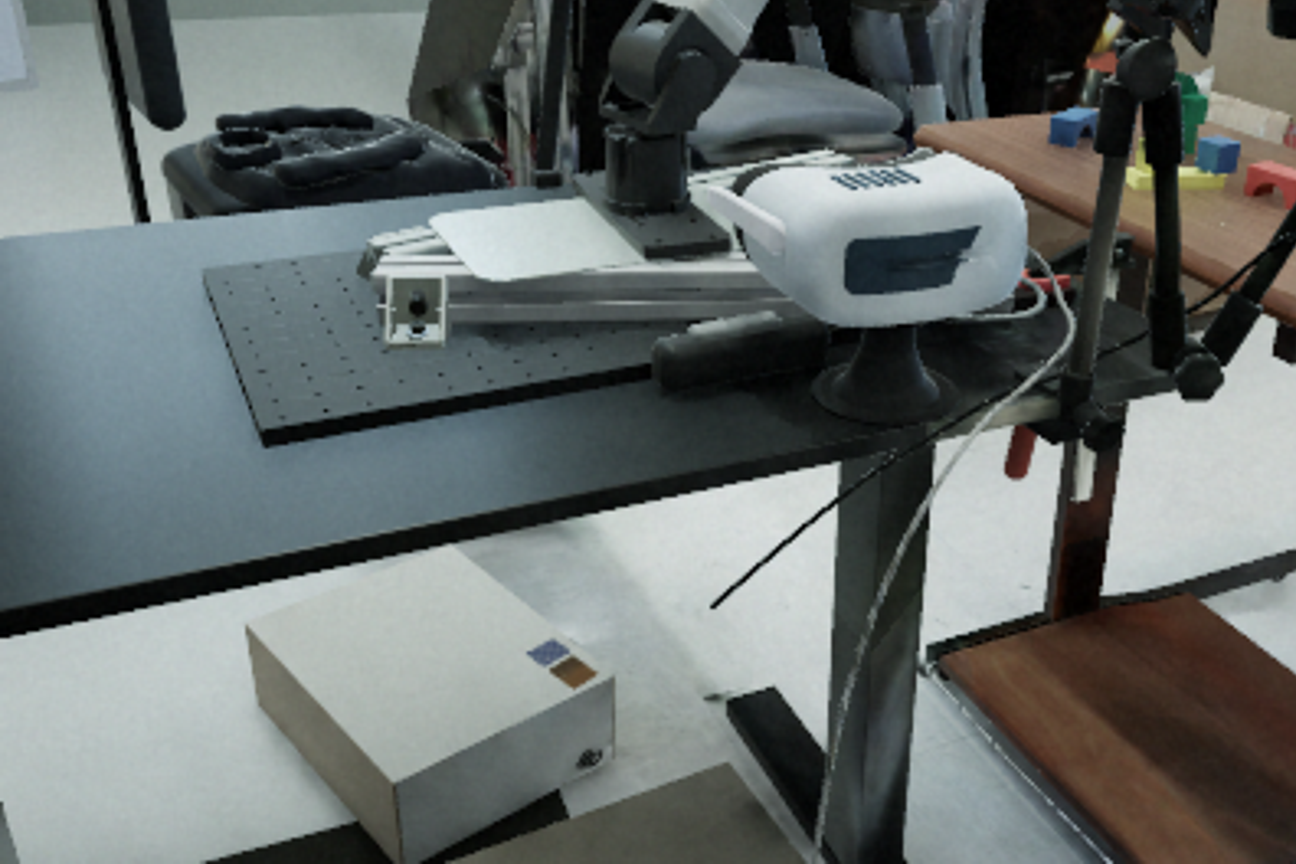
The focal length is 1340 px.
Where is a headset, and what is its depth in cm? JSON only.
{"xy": [976, 243], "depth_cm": 82.8}
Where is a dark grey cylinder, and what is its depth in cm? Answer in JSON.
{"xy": [744, 351], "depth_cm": 89.2}
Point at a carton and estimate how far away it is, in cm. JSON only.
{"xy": [417, 675], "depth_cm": 155.1}
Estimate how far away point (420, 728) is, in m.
1.468
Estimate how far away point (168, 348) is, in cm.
91.8
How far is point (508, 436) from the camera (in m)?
0.820
